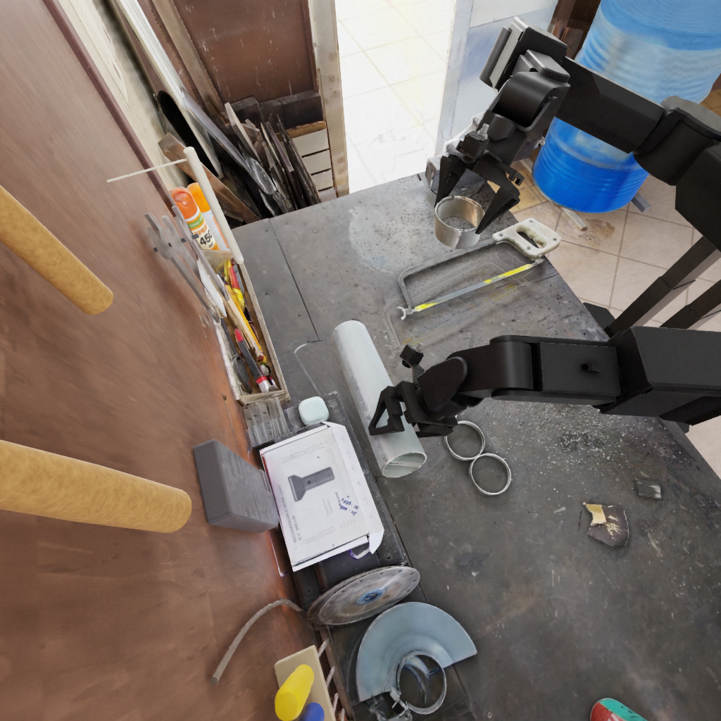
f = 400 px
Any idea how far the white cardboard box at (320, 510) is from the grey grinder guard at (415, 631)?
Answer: About 26.6 centimetres.
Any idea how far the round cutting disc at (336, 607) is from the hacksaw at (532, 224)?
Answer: About 93.3 centimetres.
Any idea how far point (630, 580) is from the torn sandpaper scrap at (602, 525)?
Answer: About 9.1 centimetres.
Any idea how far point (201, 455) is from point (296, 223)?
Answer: About 80.5 centimetres.
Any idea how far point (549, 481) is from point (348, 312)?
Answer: About 54.3 centimetres.
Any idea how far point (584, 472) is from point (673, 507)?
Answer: About 15.6 centimetres.
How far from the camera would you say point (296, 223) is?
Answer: About 106.0 centimetres.
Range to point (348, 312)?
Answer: About 93.4 centimetres.
